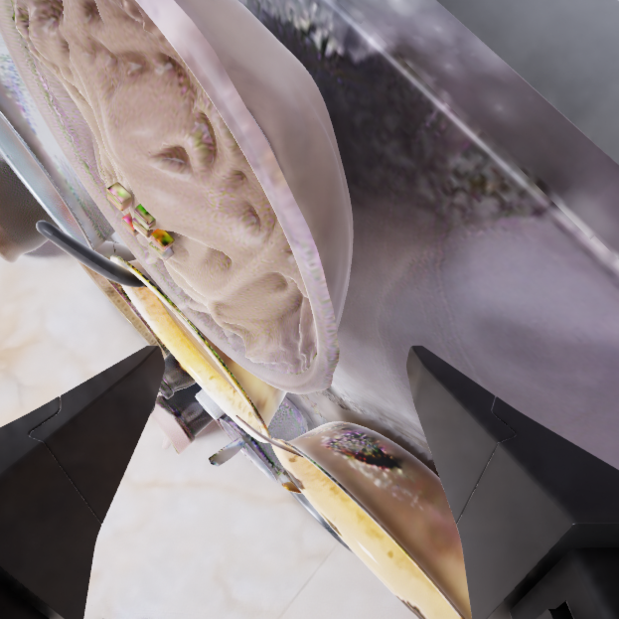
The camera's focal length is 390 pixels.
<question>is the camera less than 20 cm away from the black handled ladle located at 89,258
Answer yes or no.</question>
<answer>no</answer>
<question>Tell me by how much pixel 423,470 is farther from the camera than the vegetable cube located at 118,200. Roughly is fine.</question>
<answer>13 cm</answer>
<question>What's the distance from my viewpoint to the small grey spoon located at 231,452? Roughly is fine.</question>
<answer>41 cm</answer>
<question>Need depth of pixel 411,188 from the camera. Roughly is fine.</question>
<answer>15 cm</answer>
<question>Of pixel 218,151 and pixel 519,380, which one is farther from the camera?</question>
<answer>pixel 519,380</answer>
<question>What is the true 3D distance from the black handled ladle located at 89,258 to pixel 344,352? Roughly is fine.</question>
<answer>19 cm</answer>
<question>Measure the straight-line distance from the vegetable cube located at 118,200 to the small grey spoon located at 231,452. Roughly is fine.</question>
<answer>33 cm</answer>
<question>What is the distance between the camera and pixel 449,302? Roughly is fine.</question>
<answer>17 cm</answer>
